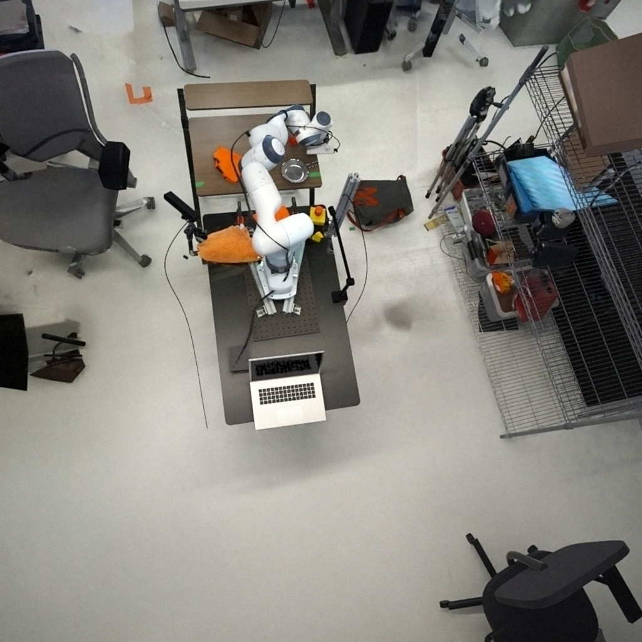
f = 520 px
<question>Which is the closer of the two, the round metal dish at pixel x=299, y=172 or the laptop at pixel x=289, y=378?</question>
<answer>The laptop.</answer>
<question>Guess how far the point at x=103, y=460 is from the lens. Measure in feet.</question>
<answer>9.2 ft.</answer>
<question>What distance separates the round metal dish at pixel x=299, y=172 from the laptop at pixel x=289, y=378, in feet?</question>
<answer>3.5 ft.</answer>
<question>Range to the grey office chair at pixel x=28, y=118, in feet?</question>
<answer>8.3 ft.</answer>
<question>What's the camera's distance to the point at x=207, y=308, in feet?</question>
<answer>10.2 ft.</answer>
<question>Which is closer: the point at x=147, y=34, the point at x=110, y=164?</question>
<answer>The point at x=110, y=164.</answer>
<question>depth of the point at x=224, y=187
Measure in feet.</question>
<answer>8.5 ft.</answer>
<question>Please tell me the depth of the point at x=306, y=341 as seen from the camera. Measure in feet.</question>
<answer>7.8 ft.</answer>
